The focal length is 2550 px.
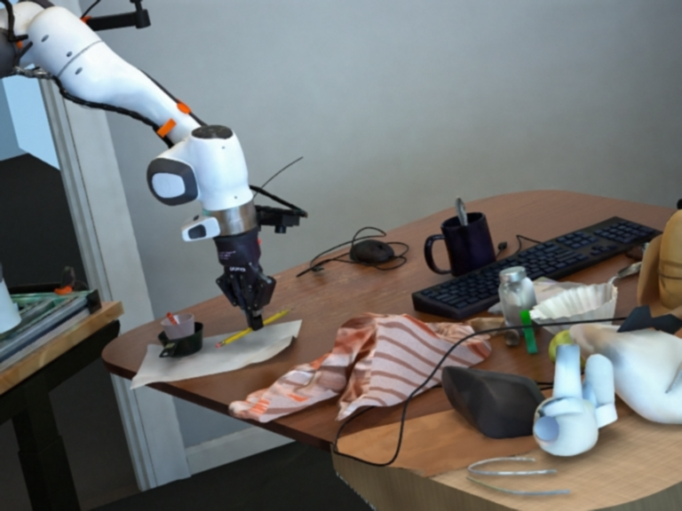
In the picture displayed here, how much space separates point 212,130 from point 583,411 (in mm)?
1025

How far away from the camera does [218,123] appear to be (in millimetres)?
6053

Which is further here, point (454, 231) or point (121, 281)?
point (121, 281)

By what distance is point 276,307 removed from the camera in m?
4.558

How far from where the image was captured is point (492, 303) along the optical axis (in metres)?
4.266

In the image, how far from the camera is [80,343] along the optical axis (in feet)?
15.884

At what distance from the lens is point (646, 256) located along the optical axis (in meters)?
4.121

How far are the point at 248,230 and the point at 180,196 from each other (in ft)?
0.416

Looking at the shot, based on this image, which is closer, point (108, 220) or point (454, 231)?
point (454, 231)

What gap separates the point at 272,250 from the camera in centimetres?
615.9

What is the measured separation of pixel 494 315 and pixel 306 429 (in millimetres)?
490

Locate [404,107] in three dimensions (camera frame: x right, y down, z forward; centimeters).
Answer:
(15.5, -36.1, 621.9)

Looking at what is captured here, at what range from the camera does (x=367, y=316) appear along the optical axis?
3996 mm

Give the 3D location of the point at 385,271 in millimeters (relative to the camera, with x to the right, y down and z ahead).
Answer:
(82, 28, 4627)

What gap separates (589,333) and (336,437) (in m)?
0.422

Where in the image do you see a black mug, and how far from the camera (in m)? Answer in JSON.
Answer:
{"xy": [472, 256], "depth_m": 4.452}

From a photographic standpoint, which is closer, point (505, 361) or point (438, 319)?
point (505, 361)

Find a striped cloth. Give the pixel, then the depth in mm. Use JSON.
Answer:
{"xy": [392, 369], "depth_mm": 3925}

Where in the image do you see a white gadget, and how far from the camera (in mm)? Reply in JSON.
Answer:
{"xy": [598, 375], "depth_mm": 3518}

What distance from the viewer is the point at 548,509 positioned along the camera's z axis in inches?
132.19
